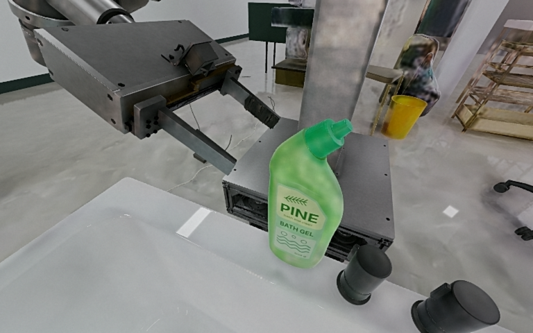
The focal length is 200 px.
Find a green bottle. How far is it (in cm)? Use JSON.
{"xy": [310, 216], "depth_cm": 22.8}
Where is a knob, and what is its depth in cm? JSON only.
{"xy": [375, 270], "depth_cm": 22.2}
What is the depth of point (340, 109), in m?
0.548
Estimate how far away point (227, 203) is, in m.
0.718
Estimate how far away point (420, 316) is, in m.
0.245
